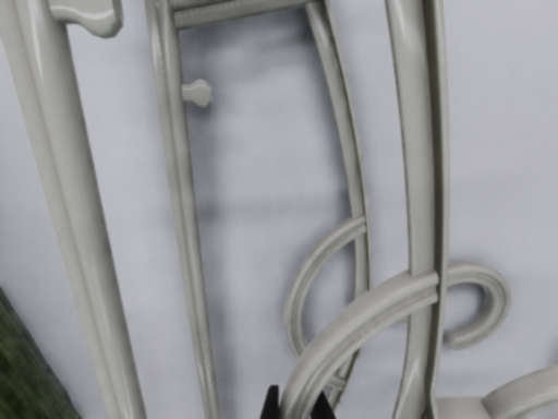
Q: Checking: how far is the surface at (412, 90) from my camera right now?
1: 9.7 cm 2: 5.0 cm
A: 2
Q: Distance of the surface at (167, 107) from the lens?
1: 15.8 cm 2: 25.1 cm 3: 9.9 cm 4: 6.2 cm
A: 3
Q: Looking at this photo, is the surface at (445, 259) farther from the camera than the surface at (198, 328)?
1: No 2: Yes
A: 1
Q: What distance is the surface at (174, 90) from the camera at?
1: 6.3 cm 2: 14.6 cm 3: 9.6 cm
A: 3
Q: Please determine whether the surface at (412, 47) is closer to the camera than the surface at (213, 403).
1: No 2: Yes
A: 2
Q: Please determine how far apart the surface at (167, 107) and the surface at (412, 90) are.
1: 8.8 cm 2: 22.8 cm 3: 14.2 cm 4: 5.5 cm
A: 1
